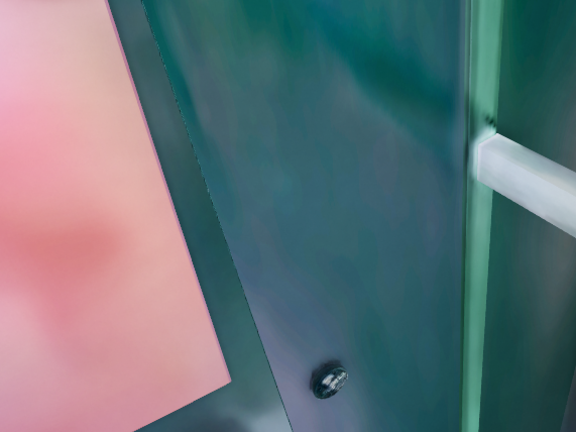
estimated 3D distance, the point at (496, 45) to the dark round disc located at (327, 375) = 0.566m
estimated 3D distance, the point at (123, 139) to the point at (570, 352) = 1.415m
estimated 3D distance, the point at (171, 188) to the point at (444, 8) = 0.404m
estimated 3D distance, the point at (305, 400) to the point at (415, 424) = 0.401m
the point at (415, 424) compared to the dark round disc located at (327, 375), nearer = The dark round disc located at (327, 375)
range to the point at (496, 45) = 0.783m
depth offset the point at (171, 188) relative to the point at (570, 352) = -0.917m
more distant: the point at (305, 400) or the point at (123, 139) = The point at (305, 400)
